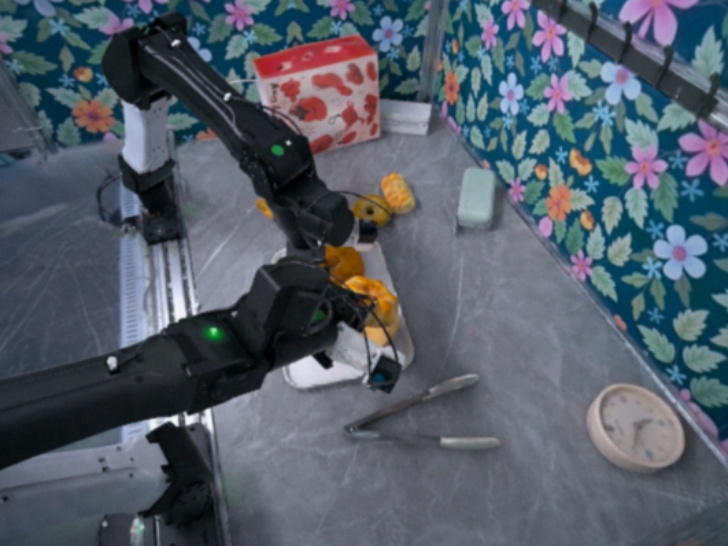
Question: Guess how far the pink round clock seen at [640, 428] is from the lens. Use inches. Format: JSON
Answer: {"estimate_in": 25.5}

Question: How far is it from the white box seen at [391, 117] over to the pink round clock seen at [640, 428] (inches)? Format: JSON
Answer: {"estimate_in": 34.6}

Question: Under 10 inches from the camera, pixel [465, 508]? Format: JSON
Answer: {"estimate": false}

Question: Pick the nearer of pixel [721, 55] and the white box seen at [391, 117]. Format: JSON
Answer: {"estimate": "pixel [721, 55]"}

